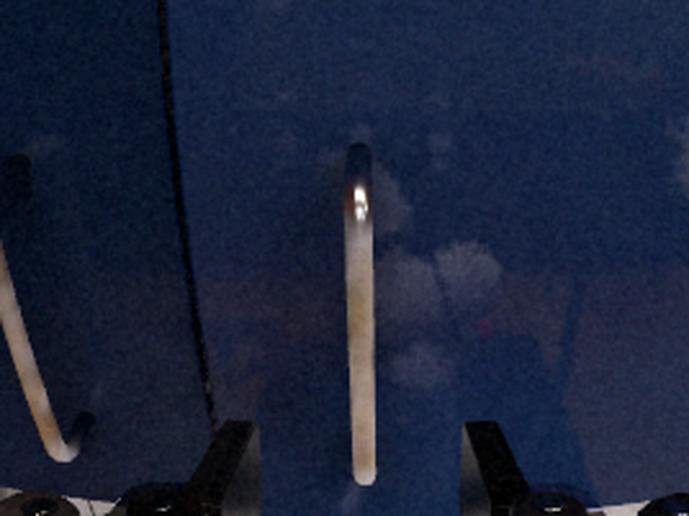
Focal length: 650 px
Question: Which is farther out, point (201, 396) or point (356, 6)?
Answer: point (201, 396)

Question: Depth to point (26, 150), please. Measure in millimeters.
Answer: about 182 millimetres

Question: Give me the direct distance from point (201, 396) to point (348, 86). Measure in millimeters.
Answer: about 122 millimetres

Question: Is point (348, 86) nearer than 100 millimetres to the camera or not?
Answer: no

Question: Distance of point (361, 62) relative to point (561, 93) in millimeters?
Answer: about 56 millimetres

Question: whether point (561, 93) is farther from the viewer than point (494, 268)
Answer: no

